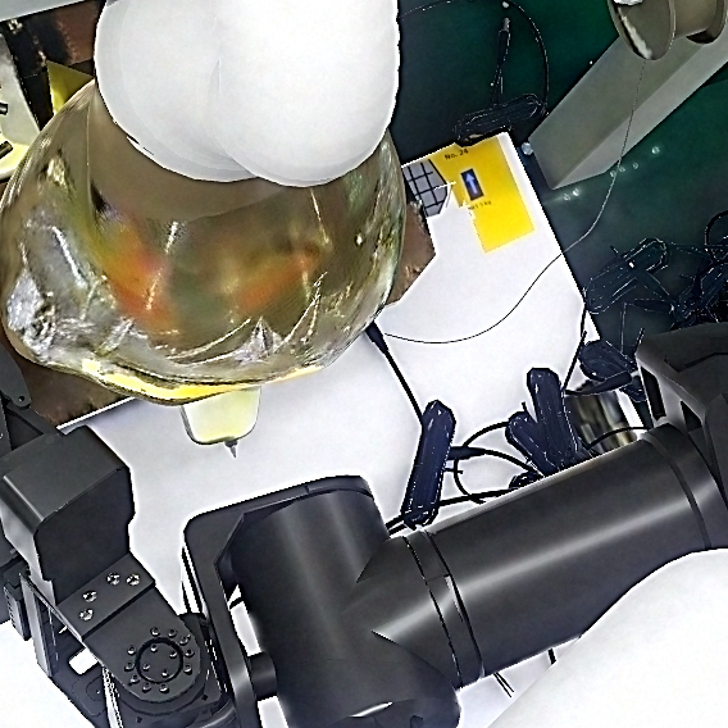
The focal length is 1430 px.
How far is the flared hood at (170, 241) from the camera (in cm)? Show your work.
Physical size ≈ 18.4 cm
Opposite edges: (0, 202), (391, 293)
Size in pixels = √((391 - 0)² + (293 - 202)²) = 401 px
Distance from the camera = focal length · physical size / size in pixels = 1430 · 18.4 / 401 = 65.6 cm
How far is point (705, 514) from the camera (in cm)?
66.5
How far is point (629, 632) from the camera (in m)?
0.239
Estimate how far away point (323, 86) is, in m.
0.436
